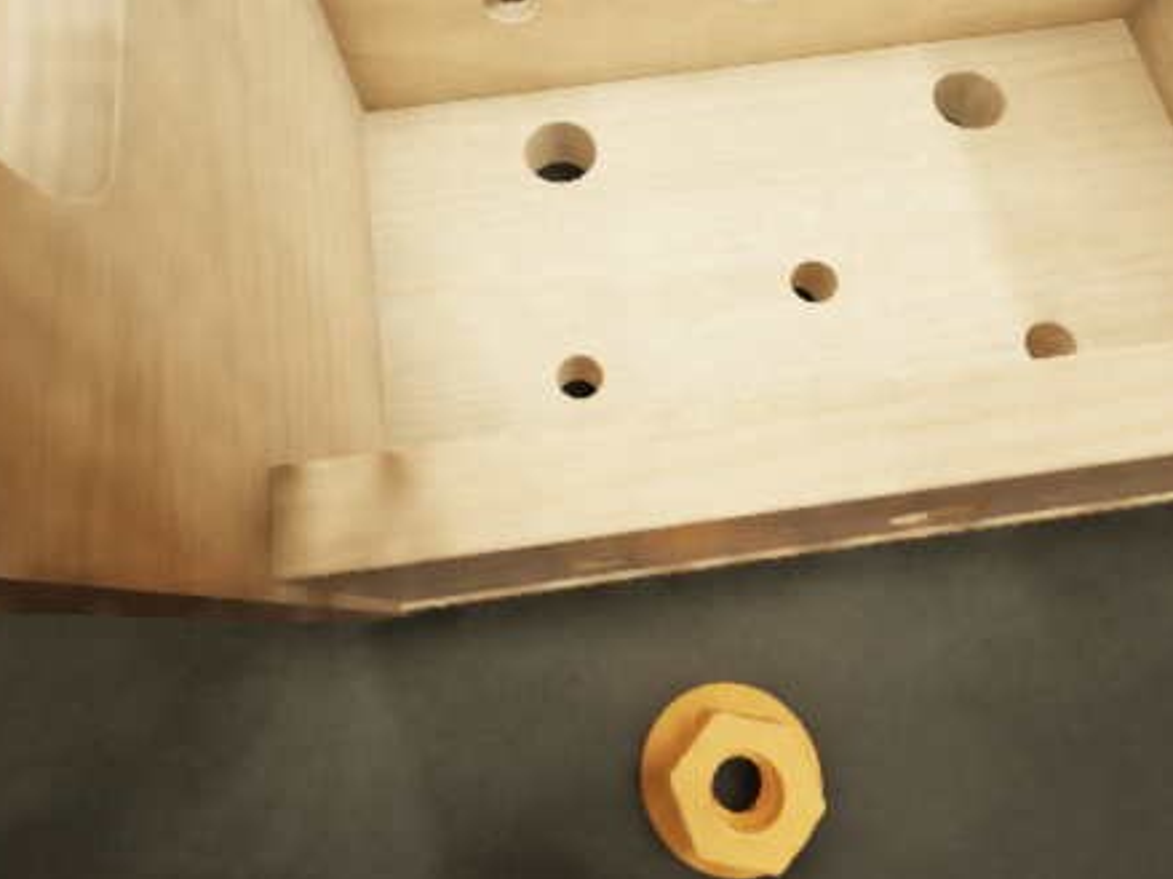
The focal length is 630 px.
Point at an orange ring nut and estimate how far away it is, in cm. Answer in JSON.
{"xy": [760, 832], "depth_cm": 10.8}
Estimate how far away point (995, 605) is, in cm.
12.9
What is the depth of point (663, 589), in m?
0.13
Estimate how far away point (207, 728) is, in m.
0.12
